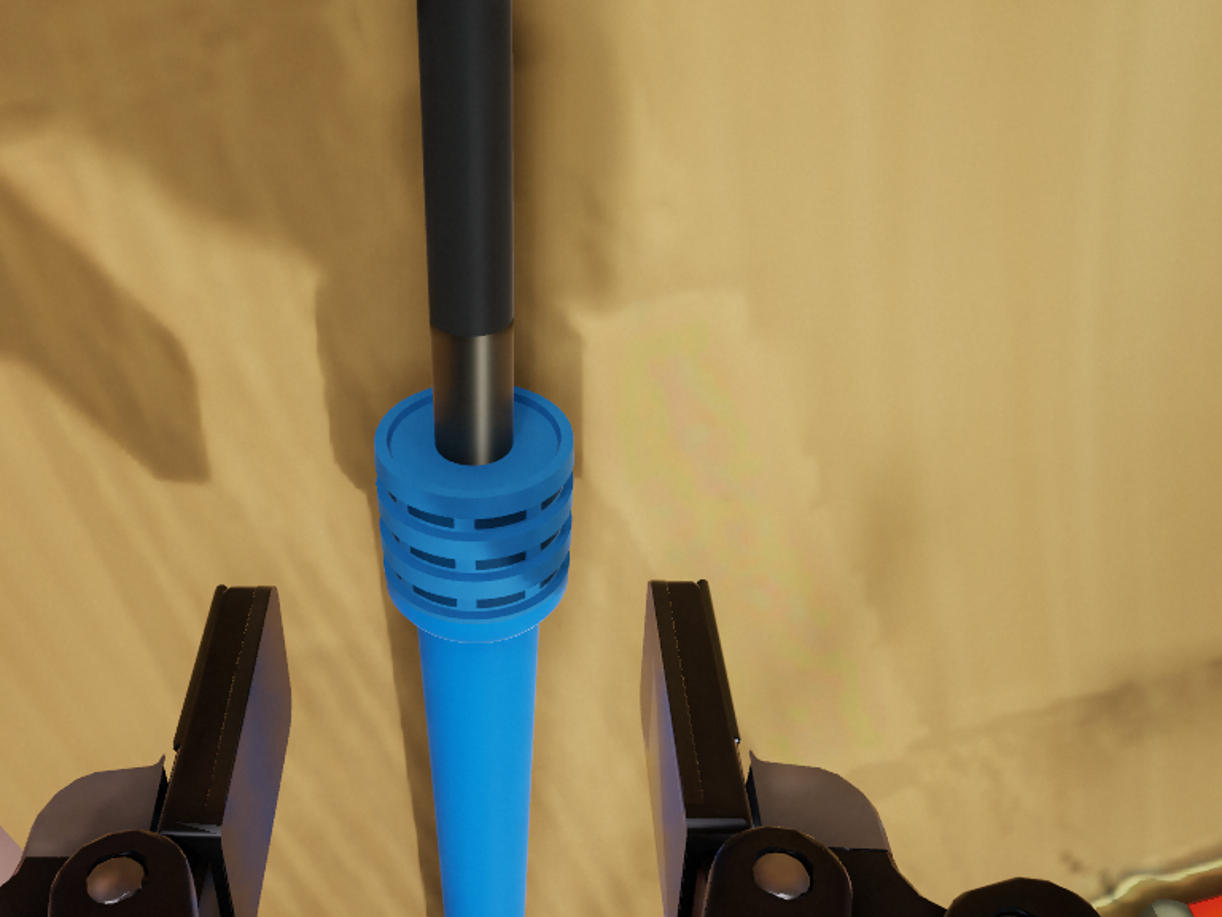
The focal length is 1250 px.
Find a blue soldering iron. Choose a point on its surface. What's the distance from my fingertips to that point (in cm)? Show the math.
Where the fingertips would meet: pixel (464, 634), depth: about 15.2 cm
Blue soldering iron: pixel (484, 605), depth: about 15.0 cm
Ahead = object depth - fingertip depth = 15.0 - 15.2 = -0.2 cm
Right of the fingertips: about 0.3 cm
Down from the fingertips: about -0.4 cm
Distance = sqrt(ahead^2 + right^2 + down^2) = sqrt((-0.2)^2 + 0.3^2 + (-0.4)^2) = 0.5 cm
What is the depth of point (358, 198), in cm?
14.6
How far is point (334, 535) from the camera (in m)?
0.173
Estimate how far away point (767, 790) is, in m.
0.120
